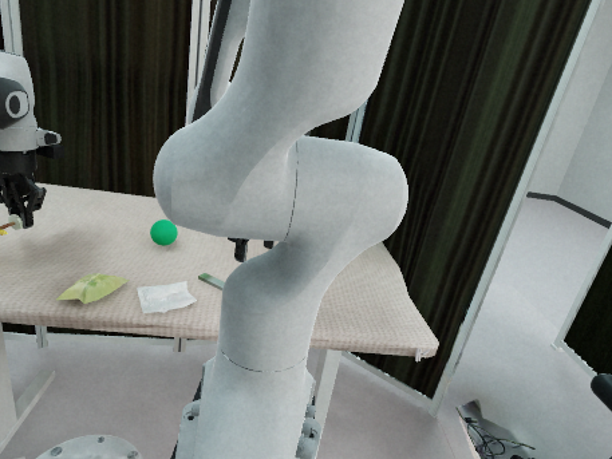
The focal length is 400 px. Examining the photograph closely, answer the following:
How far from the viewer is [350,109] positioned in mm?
307

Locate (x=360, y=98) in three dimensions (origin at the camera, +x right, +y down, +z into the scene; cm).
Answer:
(4.2, -10.1, 30.5)

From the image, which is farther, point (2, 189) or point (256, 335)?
point (2, 189)

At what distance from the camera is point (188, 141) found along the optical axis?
1.128ft

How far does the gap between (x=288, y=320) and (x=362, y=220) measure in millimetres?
130

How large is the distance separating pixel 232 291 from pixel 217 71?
27.9cm

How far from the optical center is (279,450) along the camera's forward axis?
0.418m

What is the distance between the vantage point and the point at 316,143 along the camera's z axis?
0.379 m

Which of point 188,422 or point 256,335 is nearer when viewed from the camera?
point 256,335

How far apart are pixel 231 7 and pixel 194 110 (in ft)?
0.493

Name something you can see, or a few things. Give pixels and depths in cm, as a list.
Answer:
- green ball (164, 237): 94.7 cm
- white packet (153, 296): 76.4 cm
- yellow green packet (86, 293): 72.0 cm

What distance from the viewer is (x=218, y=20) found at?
45.4cm

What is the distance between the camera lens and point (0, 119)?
67.1cm

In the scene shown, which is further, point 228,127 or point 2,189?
point 2,189

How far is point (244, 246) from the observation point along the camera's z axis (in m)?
0.722

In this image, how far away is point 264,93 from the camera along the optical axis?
296mm

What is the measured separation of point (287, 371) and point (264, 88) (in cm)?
30.1

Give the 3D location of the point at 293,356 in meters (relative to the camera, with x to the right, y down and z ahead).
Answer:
(-0.013, 0.141, 0.439)
